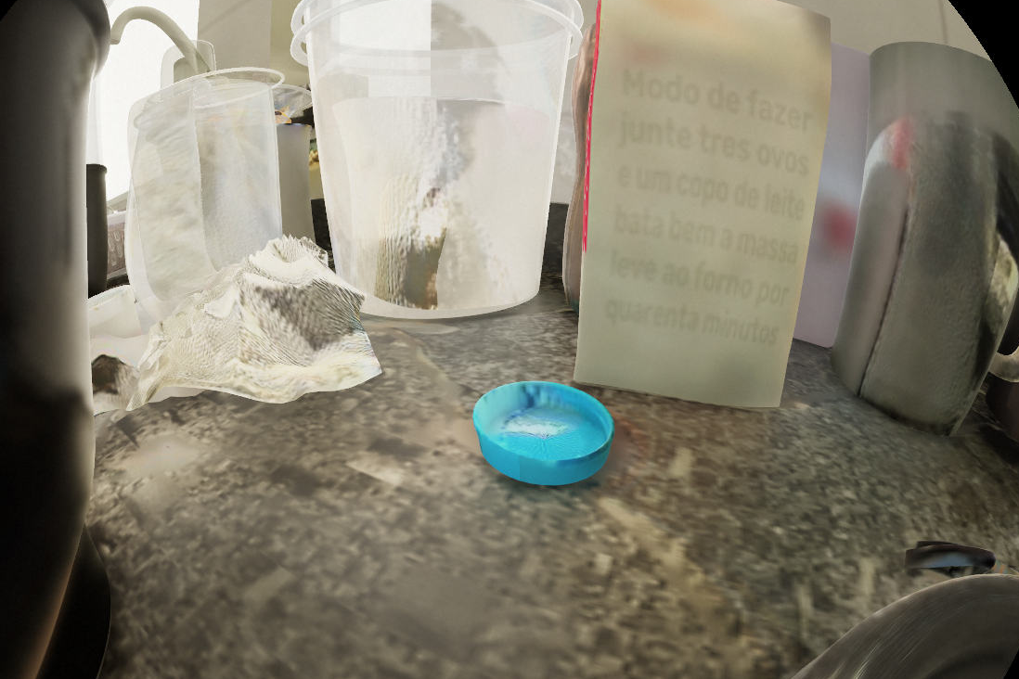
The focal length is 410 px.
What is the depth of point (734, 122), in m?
0.135
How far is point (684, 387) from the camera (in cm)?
20.2
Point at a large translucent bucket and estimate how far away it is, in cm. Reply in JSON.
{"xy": [420, 186], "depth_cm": 24.1}
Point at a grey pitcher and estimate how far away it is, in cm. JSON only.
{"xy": [900, 295], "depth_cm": 16.0}
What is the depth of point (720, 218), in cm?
15.8
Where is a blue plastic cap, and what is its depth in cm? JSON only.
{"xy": [543, 444], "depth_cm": 17.3}
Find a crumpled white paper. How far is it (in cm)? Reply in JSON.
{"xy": [245, 329], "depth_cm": 15.9}
